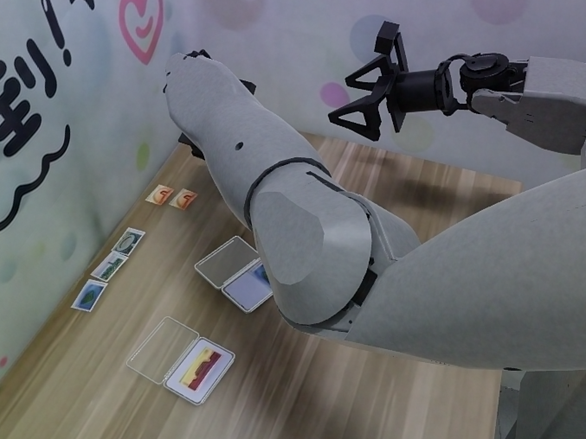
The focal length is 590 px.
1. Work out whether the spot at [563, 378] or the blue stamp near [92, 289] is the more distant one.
blue stamp near [92, 289]
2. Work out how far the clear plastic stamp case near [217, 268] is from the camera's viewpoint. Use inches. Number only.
34.2
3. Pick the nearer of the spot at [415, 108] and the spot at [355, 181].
spot at [415, 108]
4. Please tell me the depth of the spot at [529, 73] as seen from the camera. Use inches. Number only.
30.0
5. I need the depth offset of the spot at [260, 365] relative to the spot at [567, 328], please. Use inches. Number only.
18.0
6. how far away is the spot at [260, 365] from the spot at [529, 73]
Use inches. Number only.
20.2
